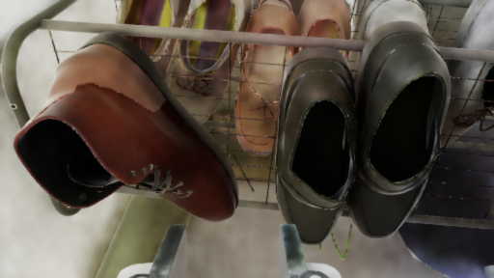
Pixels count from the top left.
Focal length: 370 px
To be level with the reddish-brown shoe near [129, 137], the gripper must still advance 19.9 centimeters.
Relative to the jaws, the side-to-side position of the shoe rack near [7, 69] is 24.7 centimeters left.
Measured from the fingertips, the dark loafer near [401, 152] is 36.4 centimeters away.
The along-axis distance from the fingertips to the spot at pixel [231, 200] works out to 32.9 centimeters.
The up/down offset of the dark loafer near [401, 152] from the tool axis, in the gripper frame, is 4.8 centimeters down.
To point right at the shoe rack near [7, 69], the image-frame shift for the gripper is up.
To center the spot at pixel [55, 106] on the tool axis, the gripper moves 15.8 centimeters left and 3.4 centimeters up.
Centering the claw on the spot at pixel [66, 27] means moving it 20.7 centimeters left and 10.4 centimeters up.
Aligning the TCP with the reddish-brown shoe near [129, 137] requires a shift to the left.
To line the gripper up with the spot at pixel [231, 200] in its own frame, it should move 1.6 centimeters left and 12.8 centimeters down.
